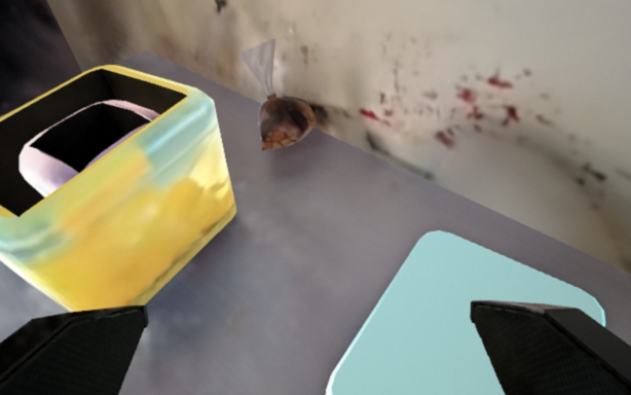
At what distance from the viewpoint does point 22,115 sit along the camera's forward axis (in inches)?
12.67

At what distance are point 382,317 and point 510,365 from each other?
0.243 m

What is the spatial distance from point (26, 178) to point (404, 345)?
32.0 cm

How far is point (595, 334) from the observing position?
0.207ft

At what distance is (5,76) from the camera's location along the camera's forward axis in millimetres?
573

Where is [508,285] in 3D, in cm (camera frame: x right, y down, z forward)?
(16.2, 7.4, 33.1)

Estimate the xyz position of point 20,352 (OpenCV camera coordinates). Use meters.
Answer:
(-0.046, 0.024, 0.061)

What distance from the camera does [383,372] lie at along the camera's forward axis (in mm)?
287

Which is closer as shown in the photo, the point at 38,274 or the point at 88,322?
the point at 88,322

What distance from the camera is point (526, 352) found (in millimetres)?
75

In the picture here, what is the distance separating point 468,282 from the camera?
335 mm

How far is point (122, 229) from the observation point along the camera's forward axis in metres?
0.291

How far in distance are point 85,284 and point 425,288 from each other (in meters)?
0.264

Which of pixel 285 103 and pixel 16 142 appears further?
pixel 285 103

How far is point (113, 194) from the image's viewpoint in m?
0.270
